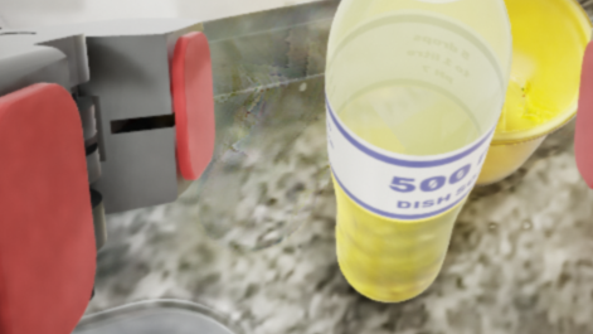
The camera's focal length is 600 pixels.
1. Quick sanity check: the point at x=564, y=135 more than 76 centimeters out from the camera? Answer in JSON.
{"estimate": false}
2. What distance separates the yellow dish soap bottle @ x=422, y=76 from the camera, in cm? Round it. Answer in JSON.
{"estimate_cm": 15}
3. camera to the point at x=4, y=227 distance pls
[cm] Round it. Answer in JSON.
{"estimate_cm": 7}
